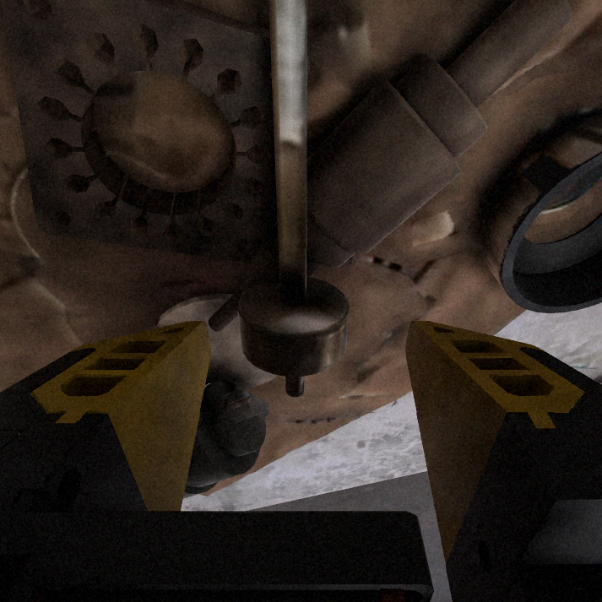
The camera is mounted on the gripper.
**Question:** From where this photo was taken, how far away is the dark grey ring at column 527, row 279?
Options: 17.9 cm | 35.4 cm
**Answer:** 17.9 cm

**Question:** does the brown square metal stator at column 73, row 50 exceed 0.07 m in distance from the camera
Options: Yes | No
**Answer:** Yes

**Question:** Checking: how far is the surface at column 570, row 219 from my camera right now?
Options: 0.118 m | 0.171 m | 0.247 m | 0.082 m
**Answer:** 0.171 m

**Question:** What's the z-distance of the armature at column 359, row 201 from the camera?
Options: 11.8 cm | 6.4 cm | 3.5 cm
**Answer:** 11.8 cm

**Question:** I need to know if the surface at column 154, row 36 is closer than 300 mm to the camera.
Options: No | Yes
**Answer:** Yes

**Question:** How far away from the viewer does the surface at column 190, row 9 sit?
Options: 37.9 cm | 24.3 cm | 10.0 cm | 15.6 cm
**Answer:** 10.0 cm

